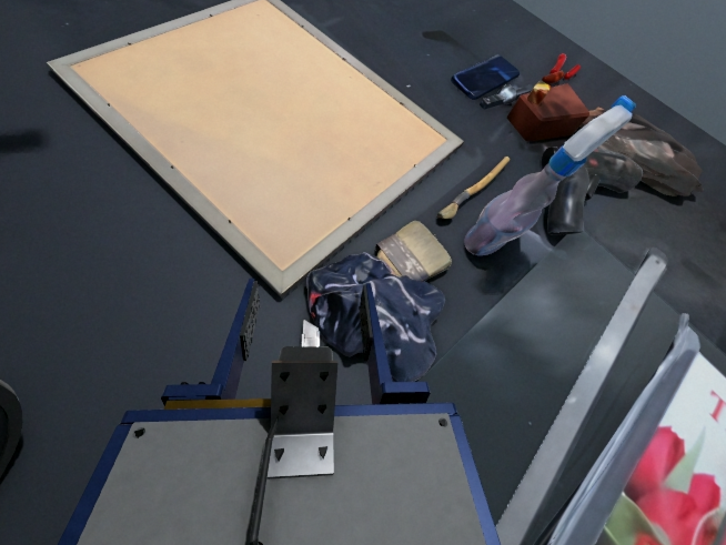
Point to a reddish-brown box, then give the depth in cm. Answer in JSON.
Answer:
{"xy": [555, 120], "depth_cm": 54.7}

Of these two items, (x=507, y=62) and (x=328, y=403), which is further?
(x=507, y=62)

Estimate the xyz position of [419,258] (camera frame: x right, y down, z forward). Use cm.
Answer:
(7.4, -1.9, 42.7)

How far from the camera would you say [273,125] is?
19.39 inches

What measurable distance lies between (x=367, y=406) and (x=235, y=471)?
0.202 ft

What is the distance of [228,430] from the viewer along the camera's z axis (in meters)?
0.146

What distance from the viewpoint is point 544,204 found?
378 millimetres

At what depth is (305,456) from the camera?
0.139 m

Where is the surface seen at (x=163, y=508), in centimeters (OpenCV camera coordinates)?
(-7.2, 8.5, 12.3)

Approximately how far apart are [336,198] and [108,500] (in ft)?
1.258

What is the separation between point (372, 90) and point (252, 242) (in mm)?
343

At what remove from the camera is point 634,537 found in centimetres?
32.8

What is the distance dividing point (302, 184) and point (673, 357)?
537 millimetres

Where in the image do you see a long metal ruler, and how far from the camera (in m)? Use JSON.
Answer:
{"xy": [542, 482], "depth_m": 0.346}

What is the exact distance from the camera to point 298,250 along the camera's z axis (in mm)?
413

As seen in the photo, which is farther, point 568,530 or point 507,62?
point 507,62

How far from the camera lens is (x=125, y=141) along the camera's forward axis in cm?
44.3

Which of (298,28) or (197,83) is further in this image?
(298,28)

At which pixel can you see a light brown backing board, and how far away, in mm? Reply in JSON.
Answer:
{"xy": [295, 115], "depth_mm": 507}

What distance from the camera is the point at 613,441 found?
0.361 metres
